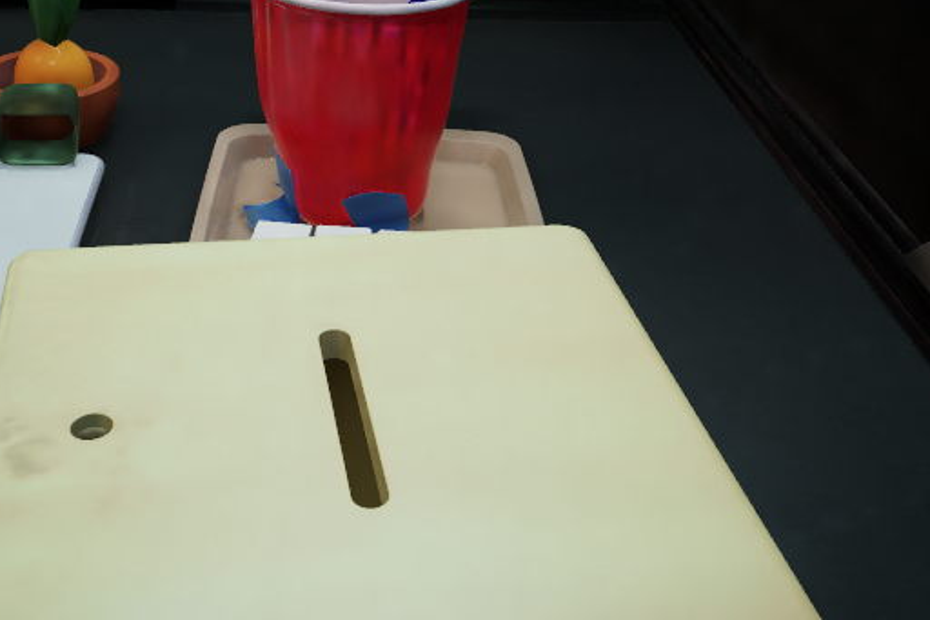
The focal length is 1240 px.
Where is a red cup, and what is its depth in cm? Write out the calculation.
Location: (336, 15)
Edges: (257, 85), (453, 85)
Span in the image = 453 - 257 = 196 px
True span ≈ 8.2 cm
Distance from the camera = focal length * true span / span in the image = 1240 * 8.2 / 196 = 51.9 cm
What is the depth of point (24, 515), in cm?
22.6
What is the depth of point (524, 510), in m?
0.236
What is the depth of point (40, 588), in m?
0.211
